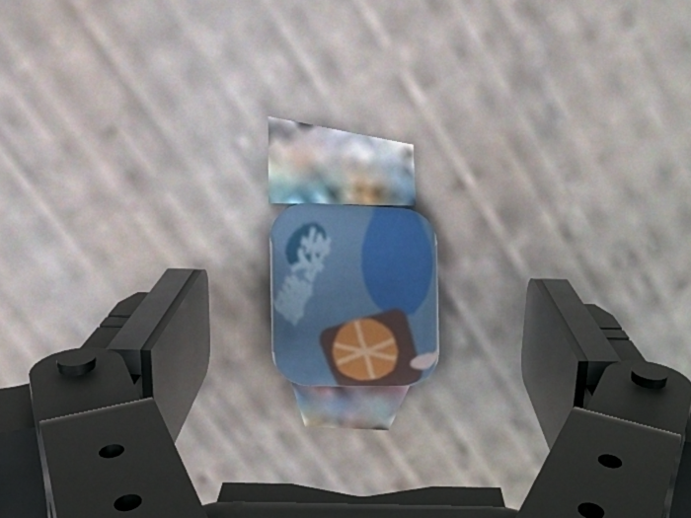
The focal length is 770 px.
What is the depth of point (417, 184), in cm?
16.4
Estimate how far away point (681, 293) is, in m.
0.172
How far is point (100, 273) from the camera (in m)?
0.168
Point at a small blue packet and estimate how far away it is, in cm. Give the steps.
Position in the image: (353, 373)
Opposite edges: (270, 274), (437, 271)
Apparent size = √((437 - 270)² + (274 - 271)²) = 167 px
Actual size ≈ 3.5 cm
Distance = focal length · actual size / apparent size = 770 · 3.5 / 167 = 16.1 cm
